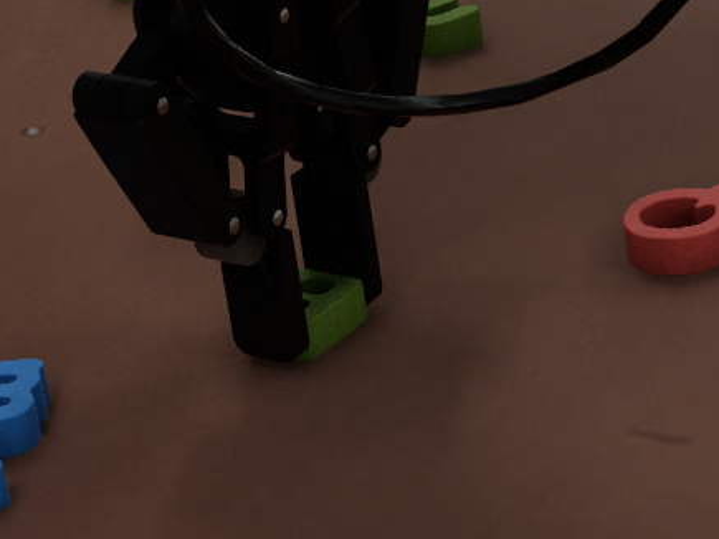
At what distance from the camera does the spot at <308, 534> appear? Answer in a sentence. The spot at <308, 534> lies at roughly 930 millimeters from the camera.
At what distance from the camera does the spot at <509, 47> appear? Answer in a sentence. The spot at <509, 47> lies at roughly 1202 millimeters from the camera.
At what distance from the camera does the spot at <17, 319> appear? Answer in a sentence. The spot at <17, 319> lies at roughly 1068 millimeters from the camera.
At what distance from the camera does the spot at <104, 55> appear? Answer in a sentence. The spot at <104, 55> lies at roughly 1246 millimeters from the camera.
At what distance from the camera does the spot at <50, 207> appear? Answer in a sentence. The spot at <50, 207> lies at roughly 1138 millimeters from the camera.
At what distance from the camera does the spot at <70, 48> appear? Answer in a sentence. The spot at <70, 48> lies at roughly 1256 millimeters from the camera.
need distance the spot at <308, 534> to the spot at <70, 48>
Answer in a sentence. The spot at <70, 48> lies at a distance from the spot at <308, 534> of about 367 millimeters.
